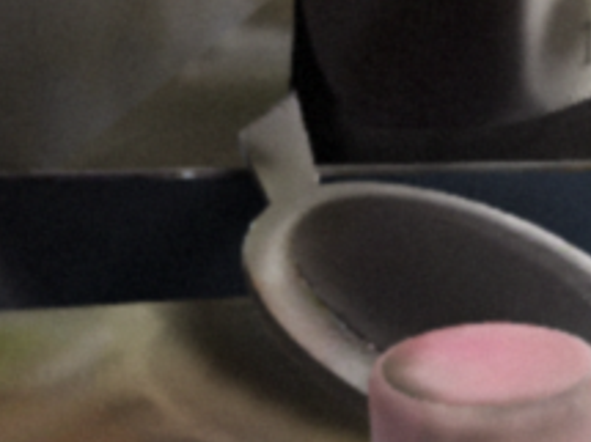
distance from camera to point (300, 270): 0.309m.
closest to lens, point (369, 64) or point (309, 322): Point (309, 322).
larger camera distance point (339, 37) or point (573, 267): Point (339, 37).
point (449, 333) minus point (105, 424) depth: -0.148m.
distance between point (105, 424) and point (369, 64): 0.181m.
